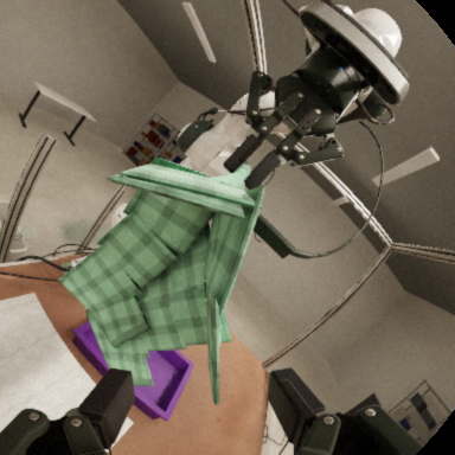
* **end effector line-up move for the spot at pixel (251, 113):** right: 5.1 cm / up: 22.0 cm
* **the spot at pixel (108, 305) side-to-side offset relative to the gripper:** left: 15.1 cm
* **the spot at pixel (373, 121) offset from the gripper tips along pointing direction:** 3.3 cm
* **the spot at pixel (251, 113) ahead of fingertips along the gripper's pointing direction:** 4.9 cm
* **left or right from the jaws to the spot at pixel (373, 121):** right
